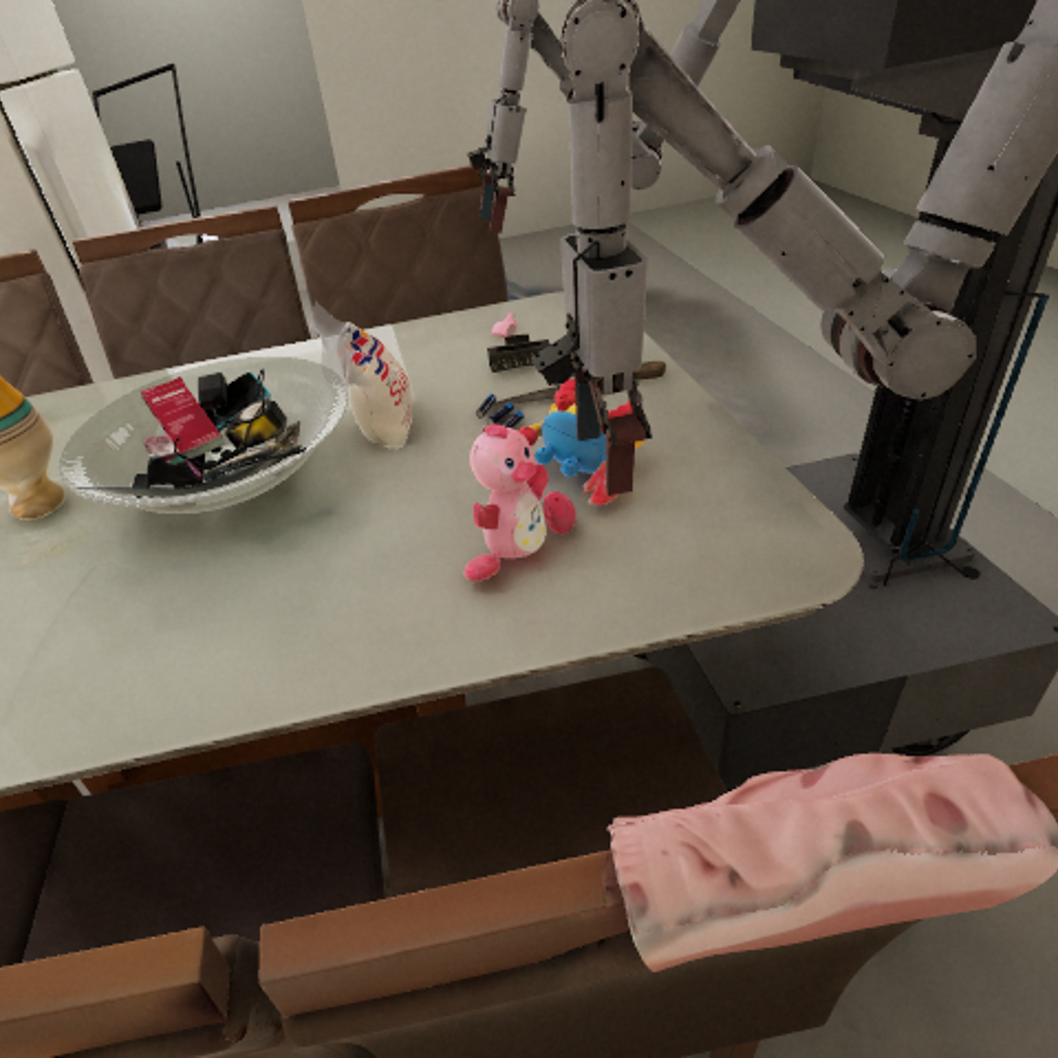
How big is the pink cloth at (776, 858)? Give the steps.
Actual size ≈ 19.5 cm
Edges: (621, 889), (1046, 807)
Size in the image = √((1046 − 621)² + (889 − 807)²) = 433 px
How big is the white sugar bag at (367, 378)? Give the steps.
Actual size ≈ 22.8 cm
Edges: (315, 303), (407, 436)
Size in the image = √((407 − 315)² + (436 − 303)²) = 162 px
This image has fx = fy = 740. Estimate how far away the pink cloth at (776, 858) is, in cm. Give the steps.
Depth = focal length × actual size ÷ size in the image = 740 × 19.5 ÷ 433 = 33.3 cm
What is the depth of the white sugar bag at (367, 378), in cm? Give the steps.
Depth = focal length × actual size ÷ size in the image = 740 × 22.8 ÷ 162 = 104.1 cm
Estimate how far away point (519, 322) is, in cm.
132.8
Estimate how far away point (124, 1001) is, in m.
0.332
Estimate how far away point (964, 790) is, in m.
0.343
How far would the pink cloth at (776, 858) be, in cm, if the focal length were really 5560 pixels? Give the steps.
Depth = focal length × actual size ÷ size in the image = 5560 × 19.5 ÷ 433 = 250.4 cm
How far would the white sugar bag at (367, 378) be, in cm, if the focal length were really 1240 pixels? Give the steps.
Depth = focal length × actual size ÷ size in the image = 1240 × 22.8 ÷ 162 = 174.5 cm
